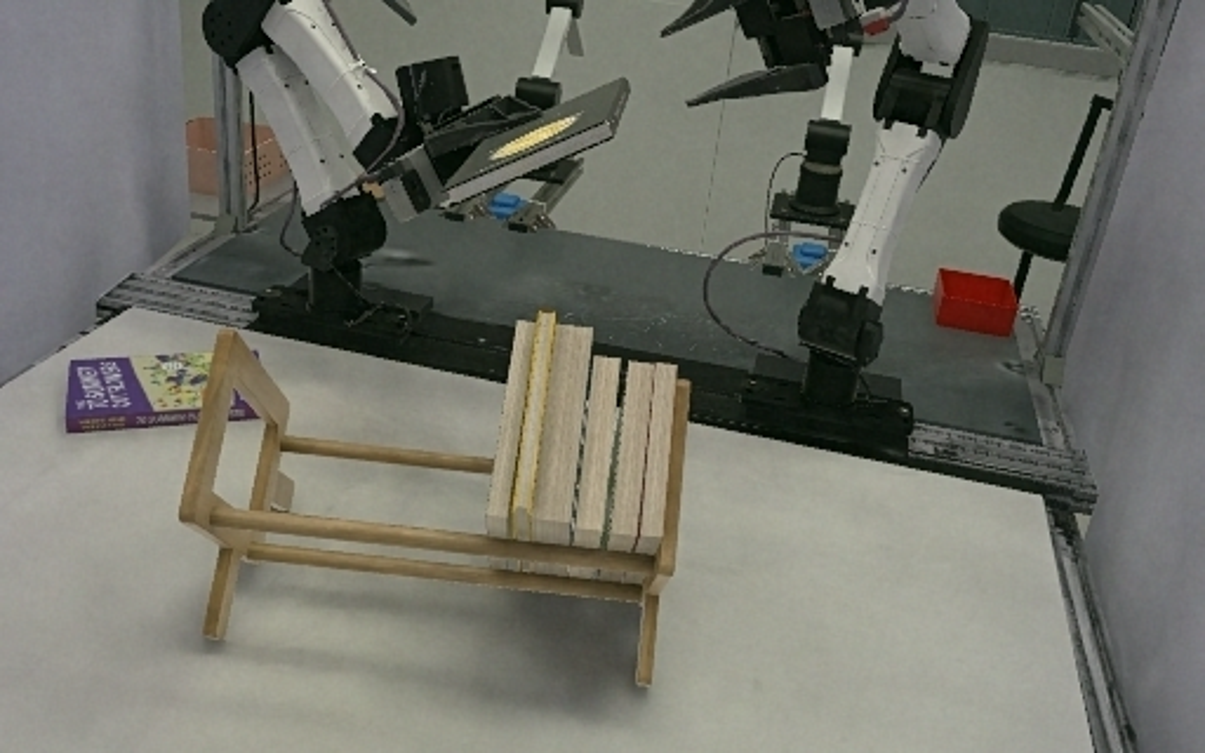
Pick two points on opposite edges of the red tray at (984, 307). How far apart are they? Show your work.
True span ≈ 12.4 cm
Opposite edges: (932, 295), (1018, 310)
Span in the image = √((1018 - 932)² + (310 - 295)²) = 87 px
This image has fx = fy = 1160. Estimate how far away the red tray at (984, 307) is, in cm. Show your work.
Depth = focal length · true span / span in the image = 1160 · 12.4 / 87 = 165.3 cm
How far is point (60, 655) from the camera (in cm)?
88.5
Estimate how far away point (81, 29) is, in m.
1.348
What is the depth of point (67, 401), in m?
1.184
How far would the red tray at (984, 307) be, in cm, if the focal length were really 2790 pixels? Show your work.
Depth = focal length · true span / span in the image = 2790 · 12.4 / 87 = 397.7 cm
